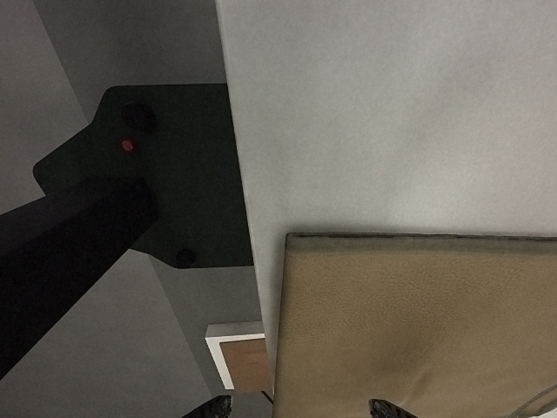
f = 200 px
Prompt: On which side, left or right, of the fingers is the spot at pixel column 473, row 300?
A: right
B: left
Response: A: right

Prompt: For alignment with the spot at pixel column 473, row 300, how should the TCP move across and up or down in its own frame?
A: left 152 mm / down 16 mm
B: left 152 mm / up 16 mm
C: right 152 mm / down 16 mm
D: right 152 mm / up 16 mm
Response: C: right 152 mm / down 16 mm

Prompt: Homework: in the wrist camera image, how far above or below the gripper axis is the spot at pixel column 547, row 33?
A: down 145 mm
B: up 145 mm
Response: B: up 145 mm

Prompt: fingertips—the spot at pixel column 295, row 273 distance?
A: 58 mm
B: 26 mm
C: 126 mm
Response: A: 58 mm

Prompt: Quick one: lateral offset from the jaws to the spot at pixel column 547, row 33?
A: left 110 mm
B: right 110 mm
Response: B: right 110 mm

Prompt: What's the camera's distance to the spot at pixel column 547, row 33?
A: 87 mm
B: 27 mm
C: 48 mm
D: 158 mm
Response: A: 87 mm

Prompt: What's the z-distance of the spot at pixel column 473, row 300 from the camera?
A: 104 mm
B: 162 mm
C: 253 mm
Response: B: 162 mm

